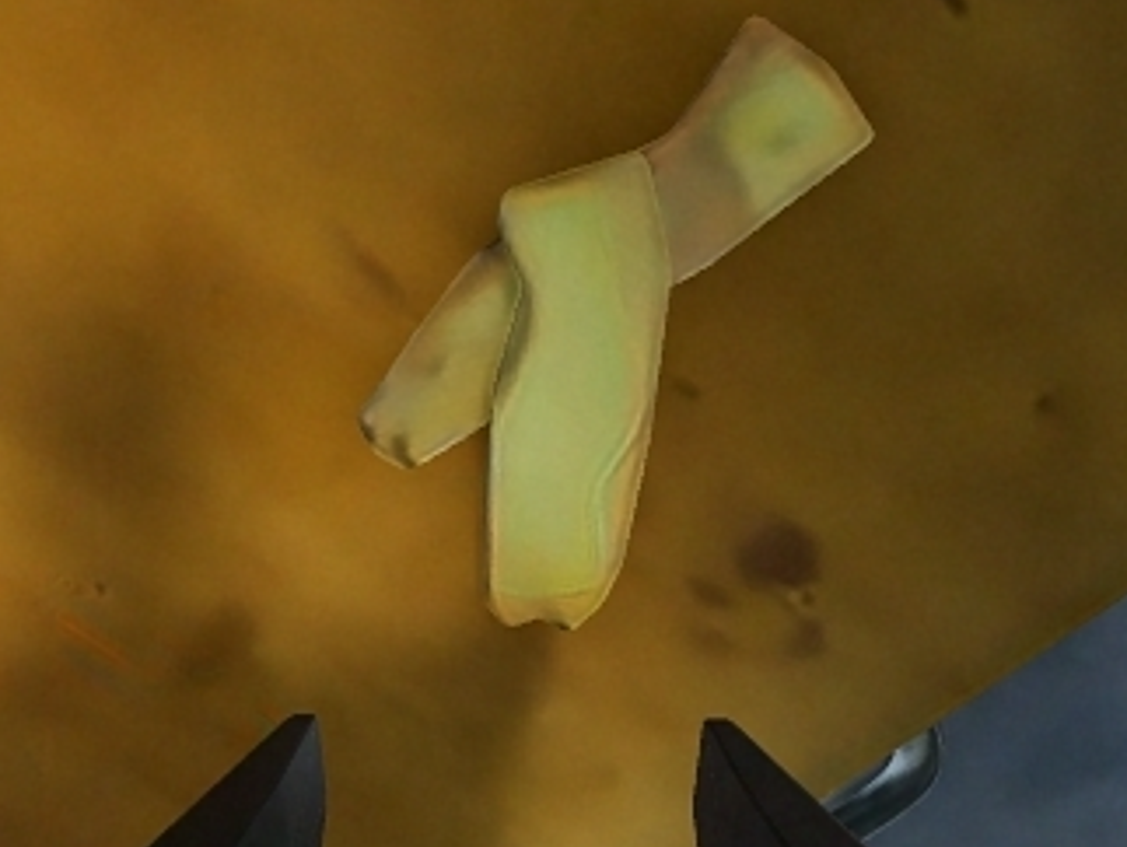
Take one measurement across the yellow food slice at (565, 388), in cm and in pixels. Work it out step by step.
True size ≈ 2.3 cm
Edges: (494, 384), (653, 393)
Size in the image = √((653 − 494)² + (393 − 384)²) = 159 px
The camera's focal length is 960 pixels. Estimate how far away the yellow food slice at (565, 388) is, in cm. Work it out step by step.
Distance = focal length × true size / size in the image = 960 × 2.3 / 159 = 13.9 cm
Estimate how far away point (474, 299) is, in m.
0.13
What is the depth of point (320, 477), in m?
0.15
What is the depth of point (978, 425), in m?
0.14
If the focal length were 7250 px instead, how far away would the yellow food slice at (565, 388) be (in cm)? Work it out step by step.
Distance = focal length × true size / size in the image = 7250 × 2.3 / 159 = 104.9 cm
